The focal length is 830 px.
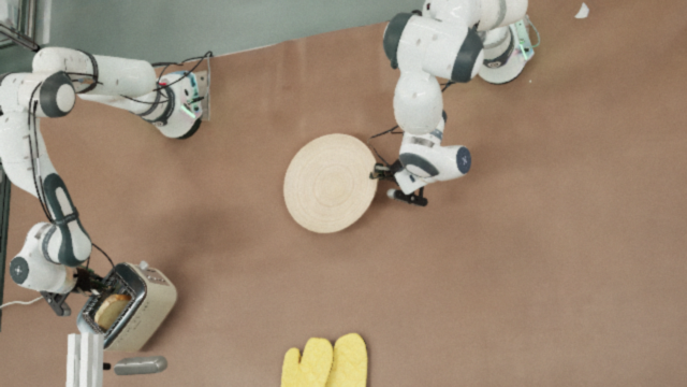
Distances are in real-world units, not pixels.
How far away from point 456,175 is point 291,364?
0.734m

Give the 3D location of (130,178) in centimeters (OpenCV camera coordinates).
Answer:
(-70.2, -4.8, 274.6)

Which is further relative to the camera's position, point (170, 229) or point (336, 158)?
point (170, 229)

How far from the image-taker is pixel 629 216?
7.013 feet

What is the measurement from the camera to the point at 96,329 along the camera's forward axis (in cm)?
242.5

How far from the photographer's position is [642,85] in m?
2.202

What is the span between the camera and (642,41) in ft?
7.312

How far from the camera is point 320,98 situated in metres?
2.552

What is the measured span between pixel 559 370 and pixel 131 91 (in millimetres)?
1375

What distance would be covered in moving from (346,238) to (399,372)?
1.354 ft

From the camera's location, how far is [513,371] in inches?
84.85

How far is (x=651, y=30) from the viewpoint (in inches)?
87.67

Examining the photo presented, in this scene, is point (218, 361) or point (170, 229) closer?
point (218, 361)

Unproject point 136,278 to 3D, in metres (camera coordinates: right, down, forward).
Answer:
(-0.596, 0.246, 2.404)

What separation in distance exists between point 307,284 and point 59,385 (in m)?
0.905

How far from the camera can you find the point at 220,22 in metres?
3.687

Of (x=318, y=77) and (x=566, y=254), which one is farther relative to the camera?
(x=318, y=77)
